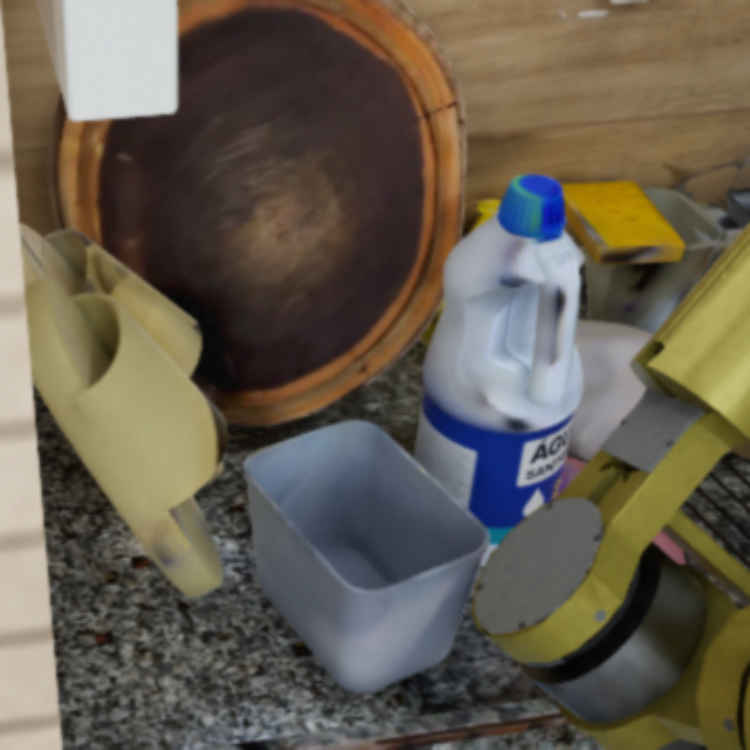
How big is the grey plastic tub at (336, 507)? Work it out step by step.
True size ~ 18.3 cm
Edges: (280, 441), (448, 651)
Size in the image = sqrt((448 - 280)**2 + (651 - 441)**2) = 269 px
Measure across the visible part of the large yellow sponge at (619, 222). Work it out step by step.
True size ~ 8.2 cm
Edges: (570, 225), (666, 220)
Size in the image = sqrt((666 - 570)**2 + (225 - 220)**2) = 96 px
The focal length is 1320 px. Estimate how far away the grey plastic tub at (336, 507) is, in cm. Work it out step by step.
Distance = focal length * true size / size in the image = 1320 * 18.3 / 269 = 89.8 cm
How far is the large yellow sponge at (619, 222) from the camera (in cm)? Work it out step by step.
Distance = focal length * true size / size in the image = 1320 * 8.2 / 96 = 112.7 cm
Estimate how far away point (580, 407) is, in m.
1.097
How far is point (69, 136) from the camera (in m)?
1.001
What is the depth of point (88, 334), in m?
0.894
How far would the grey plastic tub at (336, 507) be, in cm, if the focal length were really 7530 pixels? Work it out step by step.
Distance = focal length * true size / size in the image = 7530 * 18.3 / 269 = 512.3 cm
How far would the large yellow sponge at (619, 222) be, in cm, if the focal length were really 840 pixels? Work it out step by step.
Distance = focal length * true size / size in the image = 840 * 8.2 / 96 = 71.7 cm
